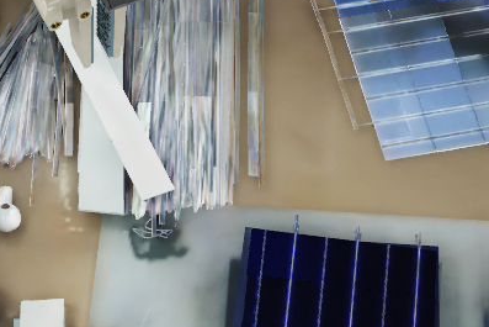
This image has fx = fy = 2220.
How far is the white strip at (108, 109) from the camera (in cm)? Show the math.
Physical size ≈ 2.1 cm
Opposite edges: (98, 115), (128, 99)
Size in the image = √((128 - 98)² + (115 - 99)²) = 34 px
Depth = focal length × physical size / size in the image = 2220 × 2.1 / 34 = 137.1 cm
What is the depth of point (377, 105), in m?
1.376
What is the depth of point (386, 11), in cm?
141.7
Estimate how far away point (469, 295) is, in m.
1.304
